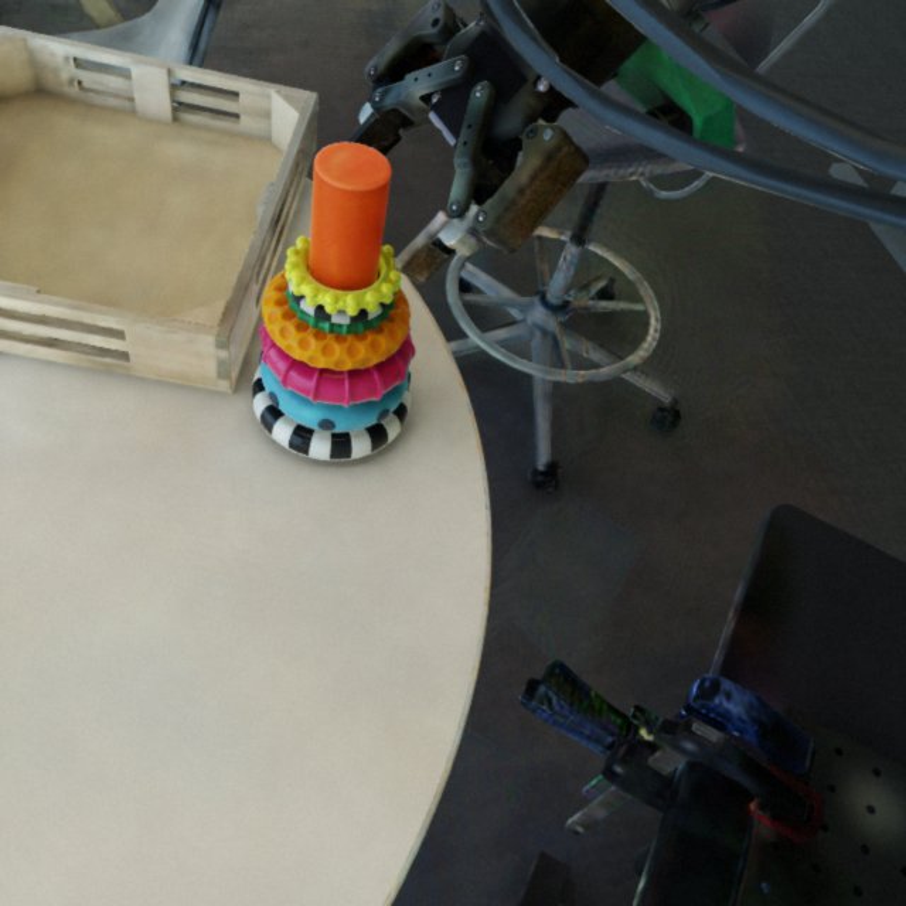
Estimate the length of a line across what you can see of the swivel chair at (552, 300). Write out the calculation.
Physical size: about 50.0 cm
Opposite edges: (446, 286), (659, 314)
Size in pixels = sqrt((659 - 446)^2 + (314 - 286)^2) = 215 px
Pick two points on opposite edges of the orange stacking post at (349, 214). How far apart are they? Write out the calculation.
Physical size: about 7.8 cm
Opposite edges: (346, 291), (353, 143)
Size in pixels = sqrt((353 - 346)^2 + (291 - 143)^2) = 148 px
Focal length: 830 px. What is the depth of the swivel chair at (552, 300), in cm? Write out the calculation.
Distance = focal length * physical size / size in pixels = 830 * 50.0 / 215 = 193.0 cm
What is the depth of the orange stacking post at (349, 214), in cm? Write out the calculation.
Distance = focal length * physical size / size in pixels = 830 * 7.8 / 148 = 43.7 cm
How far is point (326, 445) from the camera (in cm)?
52.7
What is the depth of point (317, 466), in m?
0.542
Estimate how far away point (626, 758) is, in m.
0.542
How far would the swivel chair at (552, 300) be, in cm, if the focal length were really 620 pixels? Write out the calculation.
Distance = focal length * physical size / size in pixels = 620 * 50.0 / 215 = 144.2 cm
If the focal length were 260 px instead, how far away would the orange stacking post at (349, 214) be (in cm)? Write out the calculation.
Distance = focal length * physical size / size in pixels = 260 * 7.8 / 148 = 13.7 cm
